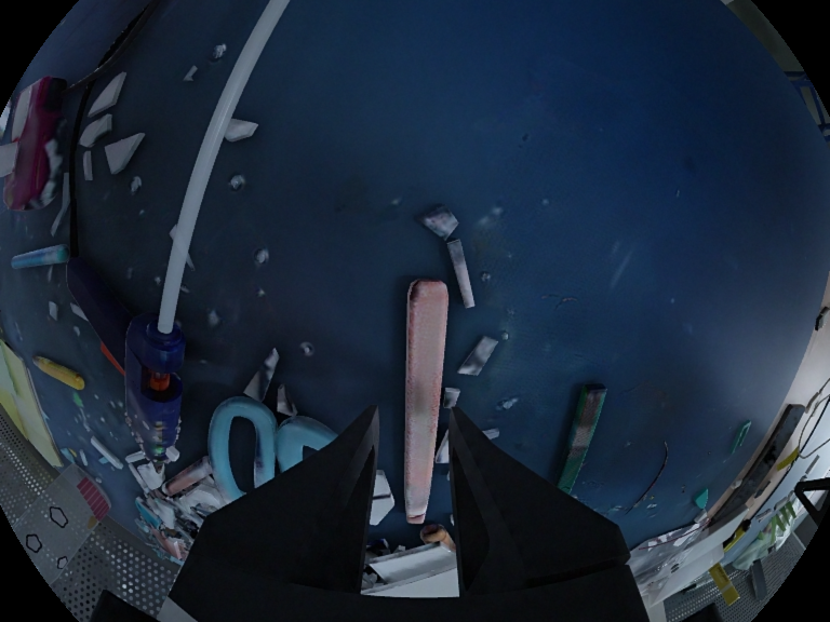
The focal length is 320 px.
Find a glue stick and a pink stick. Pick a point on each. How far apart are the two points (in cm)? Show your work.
Glue stick: pixel (239, 70), depth ~ 7.6 cm
Pink stick: pixel (416, 484), depth ~ 13.7 cm
Offset across the image ~ 18.0 cm
Depth offset = 13.7 - 7.6 = 6.1 cm
Distance = sqrt(offset across the image**2 + depth offset**2) = sqrt(18.0**2 + 6.1**2) = 19.0 cm
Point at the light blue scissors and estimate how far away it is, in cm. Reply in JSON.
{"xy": [271, 441], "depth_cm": 13.0}
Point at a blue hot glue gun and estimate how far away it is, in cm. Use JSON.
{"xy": [114, 326], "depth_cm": 10.5}
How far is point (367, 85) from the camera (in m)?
0.093
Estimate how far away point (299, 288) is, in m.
0.117
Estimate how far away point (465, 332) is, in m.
0.121
